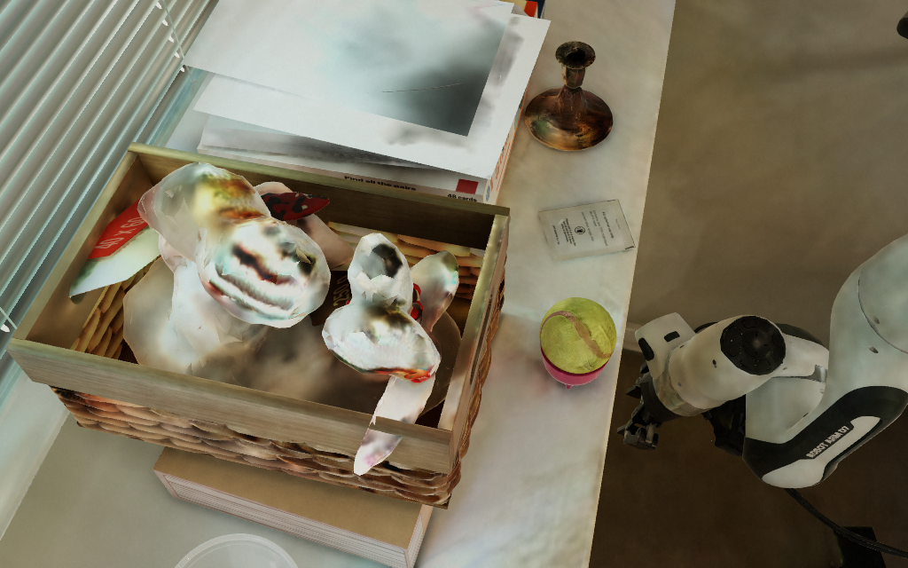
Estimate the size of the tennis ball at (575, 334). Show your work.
Actual size ≈ 6.2 cm
Edge pixels: (543, 318), (612, 352)
Apparent size = sqrt((612 - 543)^2 + (352 - 318)^2) = 77 px
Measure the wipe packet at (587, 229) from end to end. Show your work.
Actual size ≈ 8.1 cm
Edge pixels: (546, 237), (626, 222)
Apparent size = sqrt((626 - 546)^2 + (237 - 222)^2) = 81 px
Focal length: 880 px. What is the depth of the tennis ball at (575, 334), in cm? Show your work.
Distance = focal length * actual size / apparent size = 880 * 6.2 / 77 = 70.9 cm
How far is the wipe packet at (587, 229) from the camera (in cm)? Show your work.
Distance = focal length * actual size / apparent size = 880 * 8.1 / 81 = 88.0 cm
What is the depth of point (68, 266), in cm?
62.1
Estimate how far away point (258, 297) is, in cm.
54.1
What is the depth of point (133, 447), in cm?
74.1
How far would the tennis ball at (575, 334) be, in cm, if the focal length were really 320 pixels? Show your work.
Distance = focal length * actual size / apparent size = 320 * 6.2 / 77 = 25.8 cm
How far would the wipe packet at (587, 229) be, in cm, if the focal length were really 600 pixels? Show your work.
Distance = focal length * actual size / apparent size = 600 * 8.1 / 81 = 60.0 cm
